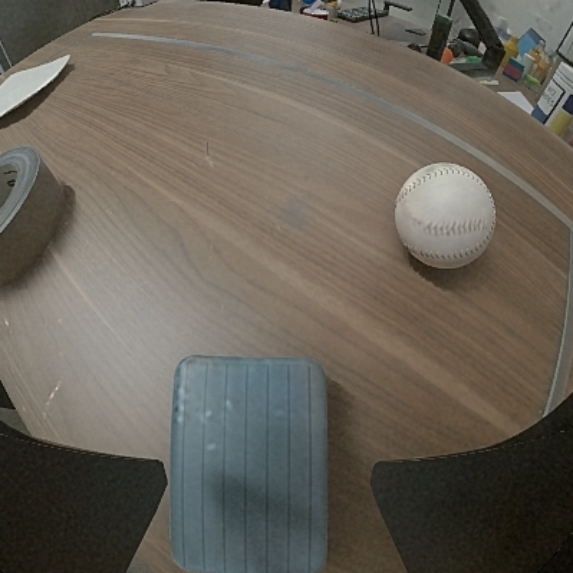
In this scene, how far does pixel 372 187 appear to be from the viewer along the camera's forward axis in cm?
24.7

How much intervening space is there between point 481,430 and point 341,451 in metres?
0.10

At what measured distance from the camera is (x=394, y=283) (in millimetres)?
210

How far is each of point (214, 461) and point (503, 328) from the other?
22.1 cm

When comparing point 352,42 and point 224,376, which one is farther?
point 352,42

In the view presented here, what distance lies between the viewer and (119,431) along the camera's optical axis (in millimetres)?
159

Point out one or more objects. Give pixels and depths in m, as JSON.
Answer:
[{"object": "white power outlet box", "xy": [135, 0], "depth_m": 0.529}, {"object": "white plate", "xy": [32, 78], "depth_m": 0.359}, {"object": "white baseball", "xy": [440, 204], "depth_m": 0.161}, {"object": "wipes canister", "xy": [567, 105], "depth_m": 0.416}]

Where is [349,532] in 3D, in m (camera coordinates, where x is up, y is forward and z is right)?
(-0.150, 0.141, 0.040)

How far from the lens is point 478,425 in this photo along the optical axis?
16.8cm

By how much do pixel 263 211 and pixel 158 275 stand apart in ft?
0.30

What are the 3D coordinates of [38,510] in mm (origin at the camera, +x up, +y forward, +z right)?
(-41, 31, -43)

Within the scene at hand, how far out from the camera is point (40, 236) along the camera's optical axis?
0.648ft

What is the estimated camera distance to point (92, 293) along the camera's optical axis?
196 mm

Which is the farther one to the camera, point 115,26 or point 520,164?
point 115,26

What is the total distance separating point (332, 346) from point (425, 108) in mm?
325

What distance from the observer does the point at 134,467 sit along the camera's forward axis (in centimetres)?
6.9

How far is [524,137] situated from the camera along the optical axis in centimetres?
31.7

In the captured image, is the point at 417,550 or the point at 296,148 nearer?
the point at 417,550
